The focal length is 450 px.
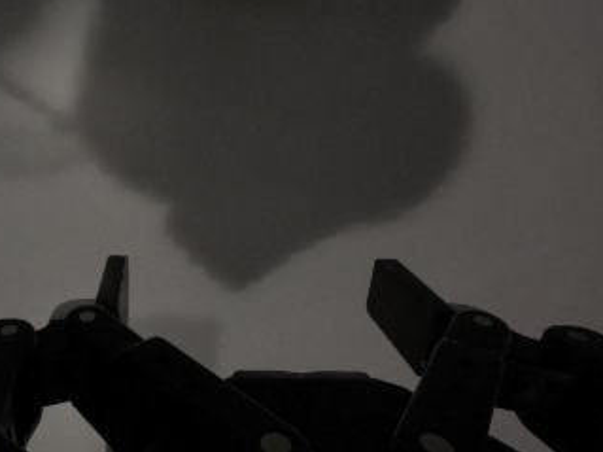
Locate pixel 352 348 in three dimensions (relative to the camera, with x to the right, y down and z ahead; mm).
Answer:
(26, 91, 366)

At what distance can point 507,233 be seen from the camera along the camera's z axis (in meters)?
0.37

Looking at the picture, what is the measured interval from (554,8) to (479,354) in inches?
10.79

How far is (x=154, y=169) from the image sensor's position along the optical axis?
27.5 centimetres

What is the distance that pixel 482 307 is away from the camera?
0.38m

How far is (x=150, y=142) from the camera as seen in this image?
26.9 centimetres

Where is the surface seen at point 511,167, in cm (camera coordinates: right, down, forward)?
(11.8, -3.7, 34.9)

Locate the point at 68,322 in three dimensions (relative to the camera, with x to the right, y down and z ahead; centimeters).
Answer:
(-5.8, 2.4, 9.9)

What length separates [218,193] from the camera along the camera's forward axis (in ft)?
0.96

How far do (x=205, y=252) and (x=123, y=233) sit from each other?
57 millimetres

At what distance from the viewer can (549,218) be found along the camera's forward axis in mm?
371

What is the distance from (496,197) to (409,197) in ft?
0.18

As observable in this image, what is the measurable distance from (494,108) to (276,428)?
11.59 inches

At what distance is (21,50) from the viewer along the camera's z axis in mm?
227

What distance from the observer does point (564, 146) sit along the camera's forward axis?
1.162 ft

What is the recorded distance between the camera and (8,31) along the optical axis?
22.1cm

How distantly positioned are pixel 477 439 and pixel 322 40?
0.24 meters
